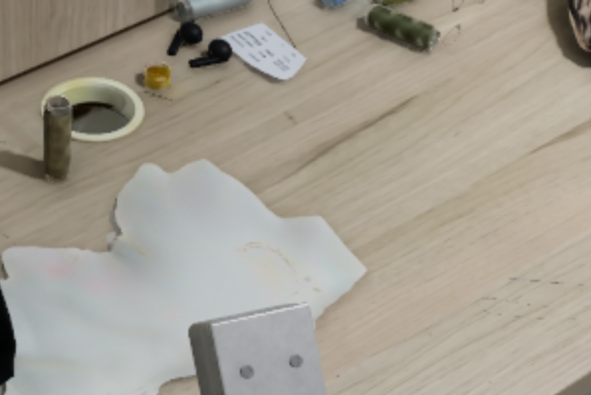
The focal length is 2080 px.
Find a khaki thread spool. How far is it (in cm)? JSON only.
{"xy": [56, 163], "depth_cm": 139.4}
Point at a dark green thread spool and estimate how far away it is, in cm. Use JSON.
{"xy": [421, 30], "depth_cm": 154.7}
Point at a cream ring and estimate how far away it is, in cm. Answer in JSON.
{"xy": [118, 102], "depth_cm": 149.3}
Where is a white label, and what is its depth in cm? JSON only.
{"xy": [250, 48], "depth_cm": 153.6}
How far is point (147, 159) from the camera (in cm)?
143.5
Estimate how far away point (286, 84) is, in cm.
151.3
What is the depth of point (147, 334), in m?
1.301
